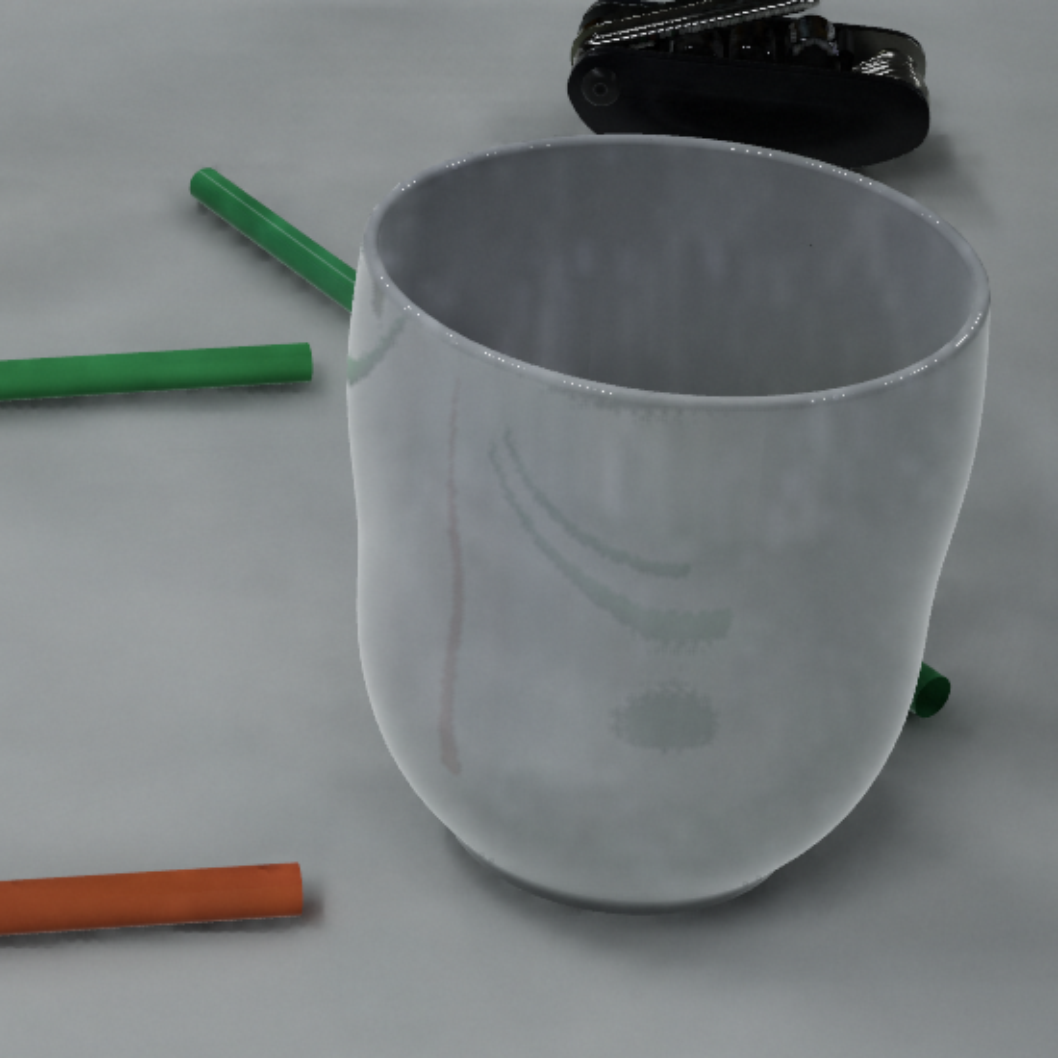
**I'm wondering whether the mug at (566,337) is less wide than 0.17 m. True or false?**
true

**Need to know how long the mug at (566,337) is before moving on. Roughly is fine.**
0.12 m

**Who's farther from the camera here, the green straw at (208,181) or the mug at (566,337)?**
the green straw

